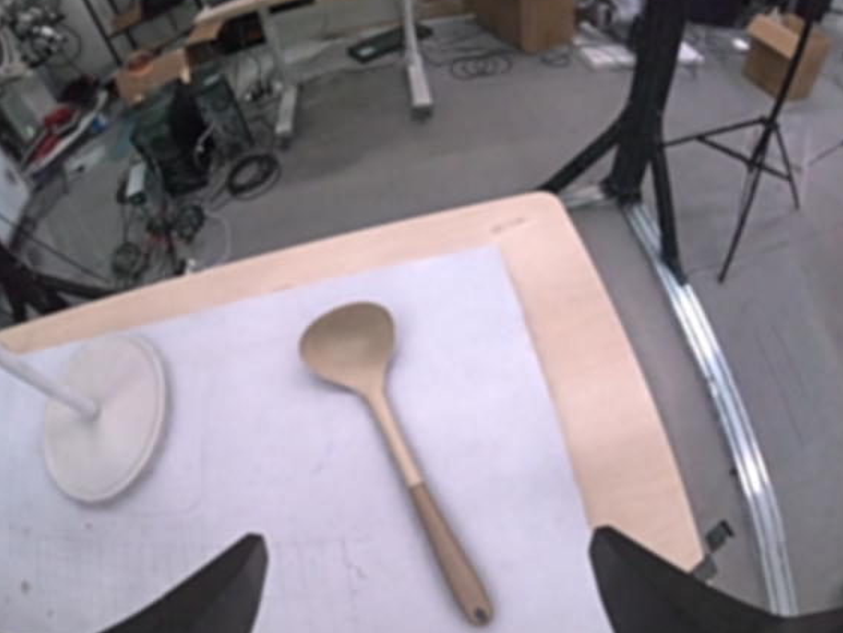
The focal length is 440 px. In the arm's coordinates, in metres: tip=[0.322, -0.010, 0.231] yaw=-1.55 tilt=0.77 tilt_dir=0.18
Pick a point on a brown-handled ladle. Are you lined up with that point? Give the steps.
Brown-handled ladle: pixel (350, 348)
Where the gripper would land if lowered straight down: (459, 544)
Offset right in the image ≈ -0.096 m
Offset up in the image ≈ 0.179 m
Image right, in the arm's axes = (cos(yaw), sin(yaw)) = (cos(-1.55), sin(-1.55)) = (0.021, -1.000)
Image up, in the arm's axes = (-sin(yaw), cos(yaw)) = (1.000, 0.021)
Move = offset right · image right + offset up · image up = -0.096 · (0.021, -1.000) + 0.179 · (1.000, 0.021) = (0.177, 0.100) m
Goal = tip + move = (0.322, -0.010) + (0.177, 0.100) = (0.499, 0.090) m
Distance to move = √(0.177² + 0.100²) = 0.203 m
Lined up (within 0.02 m)? 0.203 ≥ 0.02, so no
